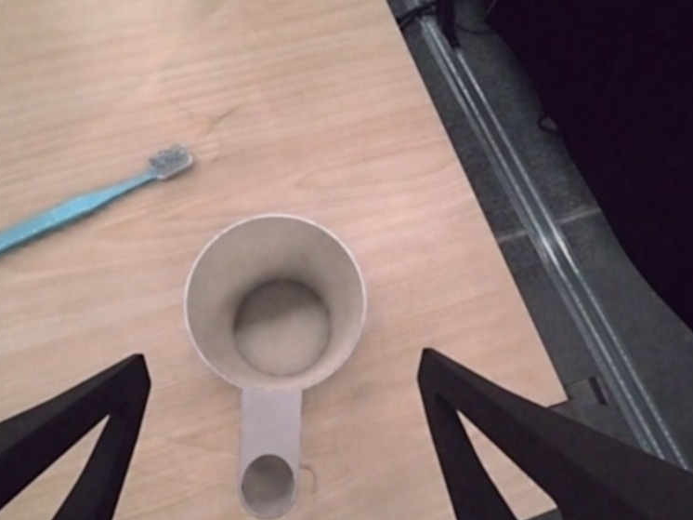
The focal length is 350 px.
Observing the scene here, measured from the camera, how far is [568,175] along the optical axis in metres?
1.093

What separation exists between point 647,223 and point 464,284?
95.4 cm

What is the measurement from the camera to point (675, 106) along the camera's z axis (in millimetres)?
857

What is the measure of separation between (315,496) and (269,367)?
8.1 cm

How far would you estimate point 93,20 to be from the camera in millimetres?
280

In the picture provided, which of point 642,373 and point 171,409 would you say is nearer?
point 171,409

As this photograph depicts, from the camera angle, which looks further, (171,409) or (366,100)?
(366,100)

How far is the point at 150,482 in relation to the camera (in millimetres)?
189

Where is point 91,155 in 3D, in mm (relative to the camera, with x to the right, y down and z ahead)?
(-191, -76, 244)

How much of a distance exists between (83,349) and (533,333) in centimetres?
30.1

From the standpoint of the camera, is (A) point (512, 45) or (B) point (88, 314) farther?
(A) point (512, 45)

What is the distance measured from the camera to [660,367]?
958mm

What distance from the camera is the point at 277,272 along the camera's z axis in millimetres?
221

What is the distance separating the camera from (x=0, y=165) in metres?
0.231

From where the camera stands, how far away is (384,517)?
206 millimetres

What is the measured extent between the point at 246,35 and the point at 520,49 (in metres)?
1.106

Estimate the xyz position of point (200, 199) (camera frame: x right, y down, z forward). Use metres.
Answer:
(-0.109, -0.043, 0.248)
